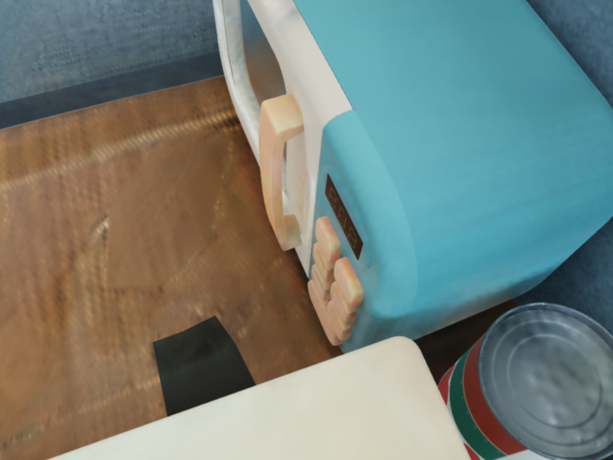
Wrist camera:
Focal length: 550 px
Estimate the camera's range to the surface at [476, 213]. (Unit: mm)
187 millimetres
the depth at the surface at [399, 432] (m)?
0.188 metres
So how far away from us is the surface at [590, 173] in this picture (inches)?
7.8 inches
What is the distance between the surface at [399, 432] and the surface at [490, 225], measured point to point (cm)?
7.8 centimetres
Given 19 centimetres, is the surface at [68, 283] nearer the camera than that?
no
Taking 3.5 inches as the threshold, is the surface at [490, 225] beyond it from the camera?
yes
